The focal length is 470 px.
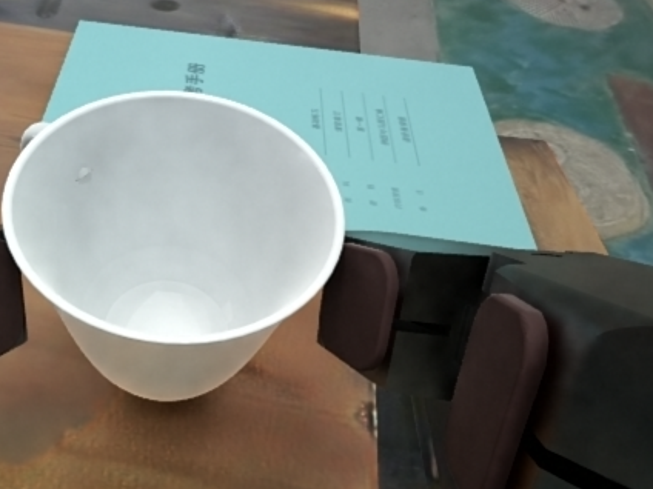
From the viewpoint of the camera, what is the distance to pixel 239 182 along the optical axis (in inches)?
6.64

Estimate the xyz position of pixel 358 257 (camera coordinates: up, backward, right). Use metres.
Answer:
(-0.005, -0.129, 0.005)

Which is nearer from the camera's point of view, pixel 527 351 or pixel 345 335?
pixel 527 351

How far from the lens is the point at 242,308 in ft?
0.596

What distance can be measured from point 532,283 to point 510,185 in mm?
291

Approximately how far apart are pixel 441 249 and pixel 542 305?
0.161 feet

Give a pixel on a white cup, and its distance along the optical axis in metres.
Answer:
(148,268), 0.185 metres

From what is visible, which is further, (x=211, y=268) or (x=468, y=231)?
(x=468, y=231)

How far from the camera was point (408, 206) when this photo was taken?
31.9cm

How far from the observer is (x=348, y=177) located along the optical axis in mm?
322

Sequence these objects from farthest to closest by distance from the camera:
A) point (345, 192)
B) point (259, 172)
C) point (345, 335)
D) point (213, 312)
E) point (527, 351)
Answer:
1. point (345, 192)
2. point (213, 312)
3. point (259, 172)
4. point (345, 335)
5. point (527, 351)

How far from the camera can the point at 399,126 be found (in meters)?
0.372

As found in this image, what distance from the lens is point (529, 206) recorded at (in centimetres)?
92.6

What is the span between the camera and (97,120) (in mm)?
144

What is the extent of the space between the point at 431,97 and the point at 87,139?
0.300 metres

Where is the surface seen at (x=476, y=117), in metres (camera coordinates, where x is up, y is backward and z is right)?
(0.073, -0.402, 0.086)

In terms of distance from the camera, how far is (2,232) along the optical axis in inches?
4.29

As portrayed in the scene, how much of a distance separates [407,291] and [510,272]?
0.104 ft
